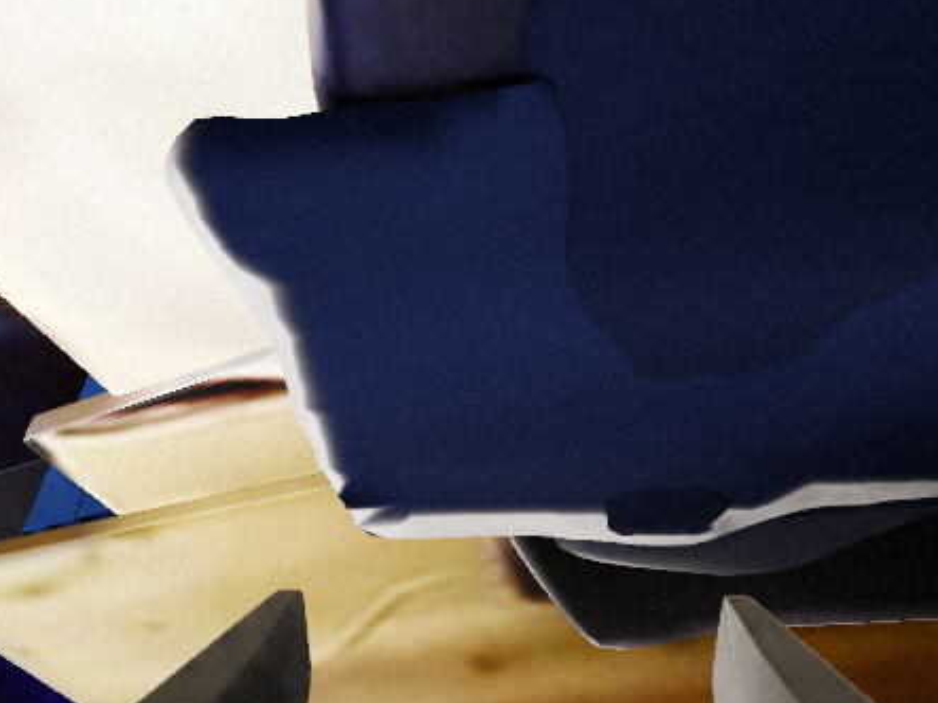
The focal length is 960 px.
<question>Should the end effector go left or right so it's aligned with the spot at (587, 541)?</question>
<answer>I'd say right.</answer>
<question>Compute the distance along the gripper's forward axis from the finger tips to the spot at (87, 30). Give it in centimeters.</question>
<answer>Looks like 21.4 cm.</answer>
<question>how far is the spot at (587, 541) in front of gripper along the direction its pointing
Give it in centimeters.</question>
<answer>The spot at (587, 541) is 21.5 cm ahead.</answer>
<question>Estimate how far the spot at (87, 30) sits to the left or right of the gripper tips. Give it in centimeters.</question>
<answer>13.0 cm to the left, roughly.</answer>
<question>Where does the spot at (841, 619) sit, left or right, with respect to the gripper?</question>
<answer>Right.</answer>
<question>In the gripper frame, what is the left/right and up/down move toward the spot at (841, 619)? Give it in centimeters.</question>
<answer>Aligning the claw with the spot at (841, 619) in the gripper's frame takes 14.6 cm to the right and 22.5 cm down.</answer>
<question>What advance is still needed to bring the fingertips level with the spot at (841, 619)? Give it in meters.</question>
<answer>0.251 m in the pointing direction.</answer>
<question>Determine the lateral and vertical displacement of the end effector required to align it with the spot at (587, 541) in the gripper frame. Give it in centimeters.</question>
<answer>It's 2.5 cm to the right and 15.2 cm down.</answer>
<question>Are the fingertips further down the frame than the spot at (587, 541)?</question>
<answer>Yes.</answer>
